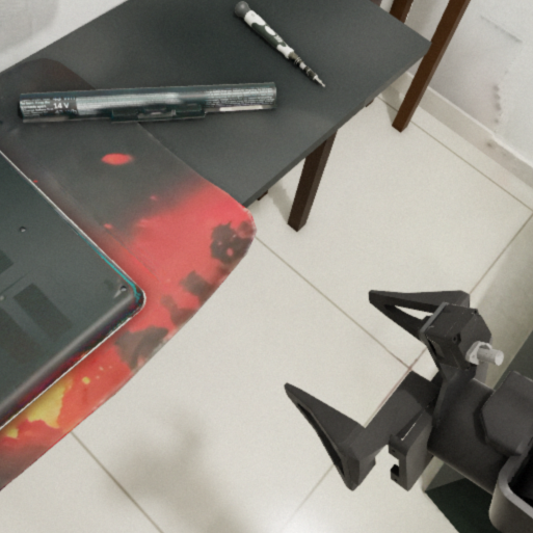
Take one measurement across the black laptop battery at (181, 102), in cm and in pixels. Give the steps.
Actual size ≈ 27.3 cm
Opposite edges: (20, 109), (276, 99)
Apparent size = √((276 − 20)² + (109 − 99)²) = 256 px
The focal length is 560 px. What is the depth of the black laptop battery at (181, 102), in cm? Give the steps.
Depth = focal length × actual size ÷ apparent size = 560 × 27.3 ÷ 256 = 59.7 cm
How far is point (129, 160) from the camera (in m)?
0.59
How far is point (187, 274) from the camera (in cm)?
53.9
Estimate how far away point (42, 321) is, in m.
0.48
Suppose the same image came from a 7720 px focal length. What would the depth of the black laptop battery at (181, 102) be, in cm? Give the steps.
Depth = focal length × actual size ÷ apparent size = 7720 × 27.3 ÷ 256 = 823.3 cm
